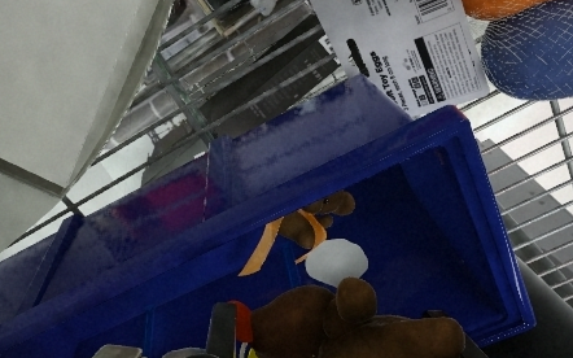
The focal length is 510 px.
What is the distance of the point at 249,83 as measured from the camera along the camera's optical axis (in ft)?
2.819

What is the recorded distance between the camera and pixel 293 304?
0.513ft

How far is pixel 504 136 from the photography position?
4.052 feet

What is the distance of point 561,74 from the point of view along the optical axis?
28.5cm

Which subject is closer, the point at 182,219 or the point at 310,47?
the point at 182,219

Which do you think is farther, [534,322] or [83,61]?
[534,322]

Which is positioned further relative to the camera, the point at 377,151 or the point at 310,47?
the point at 310,47

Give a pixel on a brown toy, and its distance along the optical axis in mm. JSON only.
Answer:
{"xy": [306, 334], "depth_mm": 154}

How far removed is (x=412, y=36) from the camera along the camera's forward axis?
304 millimetres

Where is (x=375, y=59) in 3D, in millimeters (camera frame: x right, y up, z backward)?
(54, 73, -319)

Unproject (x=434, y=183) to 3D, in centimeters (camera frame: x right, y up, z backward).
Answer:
(7.4, -0.3, -26.4)

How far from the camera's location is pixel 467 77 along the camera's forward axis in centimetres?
31.2

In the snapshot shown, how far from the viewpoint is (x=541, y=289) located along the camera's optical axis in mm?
322

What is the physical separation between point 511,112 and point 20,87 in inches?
12.26

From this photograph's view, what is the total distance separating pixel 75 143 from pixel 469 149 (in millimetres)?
154

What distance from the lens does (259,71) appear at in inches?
34.02

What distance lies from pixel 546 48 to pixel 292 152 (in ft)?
0.467

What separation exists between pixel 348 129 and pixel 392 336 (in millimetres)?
141
